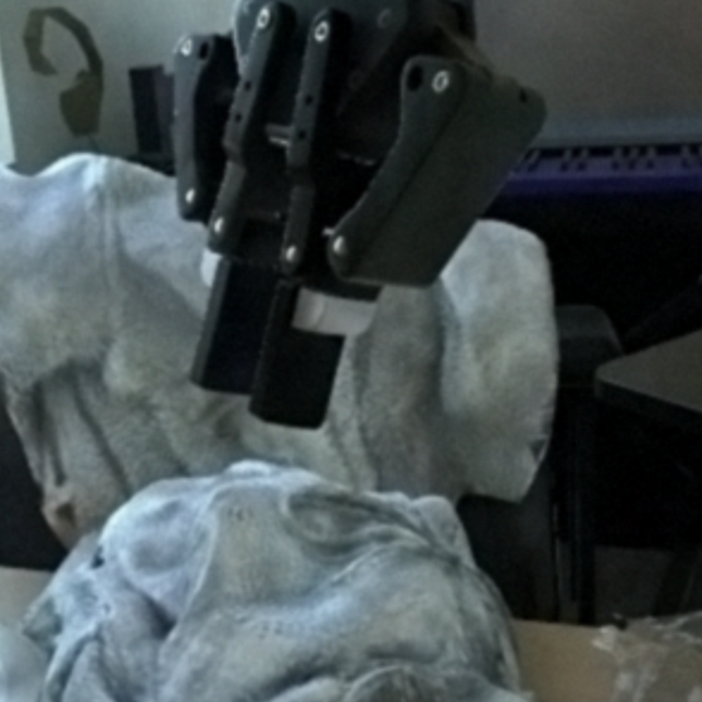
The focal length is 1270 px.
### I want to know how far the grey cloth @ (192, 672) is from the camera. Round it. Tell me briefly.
About 51 centimeters from the camera.

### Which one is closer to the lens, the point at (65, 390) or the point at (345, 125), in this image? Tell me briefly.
Looks like the point at (345, 125).

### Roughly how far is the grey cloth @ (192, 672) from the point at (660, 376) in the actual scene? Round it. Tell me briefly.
approx 62 centimeters

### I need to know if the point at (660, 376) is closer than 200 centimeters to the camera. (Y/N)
Y

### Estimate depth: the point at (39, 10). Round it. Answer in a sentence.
It's about 197 centimeters away.

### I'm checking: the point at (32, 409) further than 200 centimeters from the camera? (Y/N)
N

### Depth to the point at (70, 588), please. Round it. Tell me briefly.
Maybe 60 centimeters.

